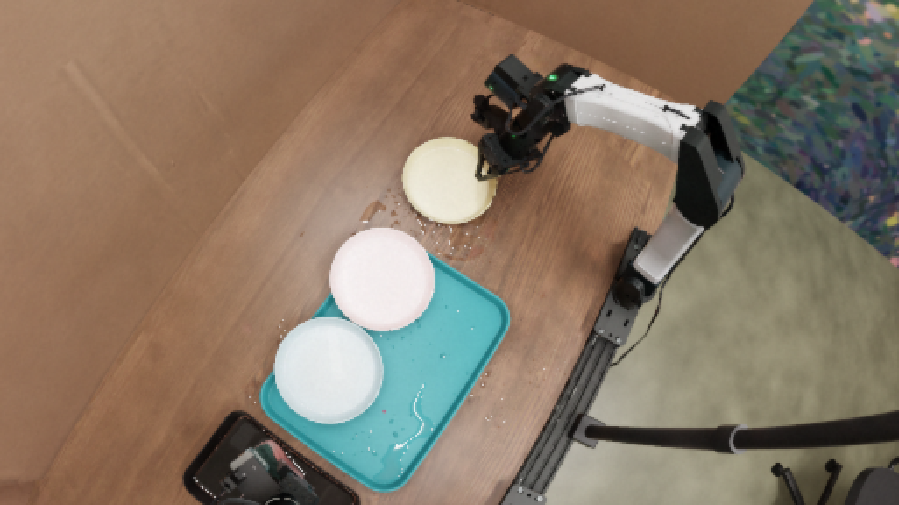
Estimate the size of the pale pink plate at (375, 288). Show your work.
True size ≈ 18.3 cm
Opposite edges: (345, 242), (418, 315)
Size in pixels = √((418 - 345)² + (315 - 242)²) = 103 px
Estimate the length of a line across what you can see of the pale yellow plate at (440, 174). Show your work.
True size ≈ 18.1 cm
Opposite edges: (425, 142), (469, 220)
Size in pixels = √((469 - 425)² + (220 - 142)²) = 90 px
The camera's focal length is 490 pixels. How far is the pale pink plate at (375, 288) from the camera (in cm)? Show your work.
Depth = focal length × true size / size in pixels = 490 × 18.3 / 103 = 87.1 cm
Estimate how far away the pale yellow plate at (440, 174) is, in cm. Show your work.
Depth = focal length × true size / size in pixels = 490 × 18.1 / 90 = 98.5 cm
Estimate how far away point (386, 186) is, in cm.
95.4
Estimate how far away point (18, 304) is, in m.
0.51
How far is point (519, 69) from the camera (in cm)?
70.5
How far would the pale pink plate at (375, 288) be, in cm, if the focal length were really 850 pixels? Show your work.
Depth = focal length × true size / size in pixels = 850 × 18.3 / 103 = 151.0 cm
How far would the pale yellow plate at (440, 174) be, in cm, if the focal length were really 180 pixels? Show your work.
Depth = focal length × true size / size in pixels = 180 × 18.1 / 90 = 36.2 cm
